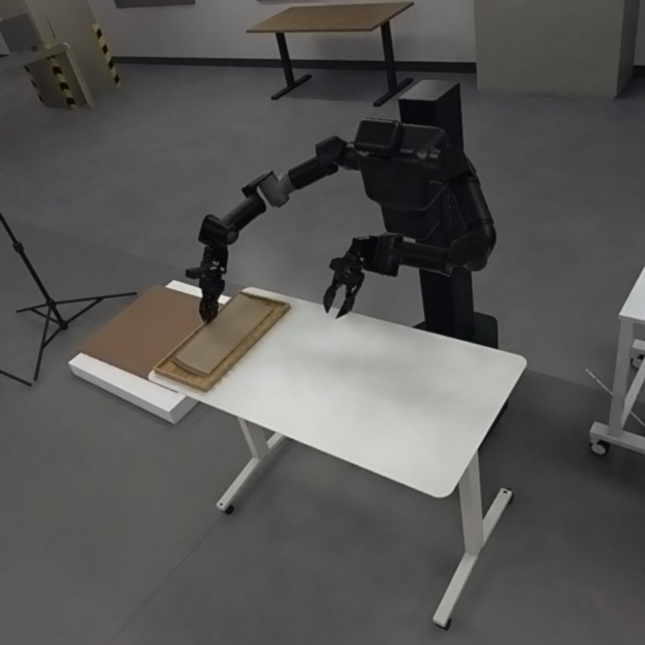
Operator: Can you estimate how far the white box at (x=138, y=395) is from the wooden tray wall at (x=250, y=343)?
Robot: 126 centimeters
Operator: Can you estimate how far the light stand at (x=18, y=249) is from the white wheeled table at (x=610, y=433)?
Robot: 327 centimeters
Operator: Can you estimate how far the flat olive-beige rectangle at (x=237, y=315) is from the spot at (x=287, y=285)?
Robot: 159 centimeters
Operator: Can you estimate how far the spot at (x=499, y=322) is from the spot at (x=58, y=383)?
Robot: 250 centimeters
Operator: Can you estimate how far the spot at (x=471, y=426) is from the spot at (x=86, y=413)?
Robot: 234 centimeters
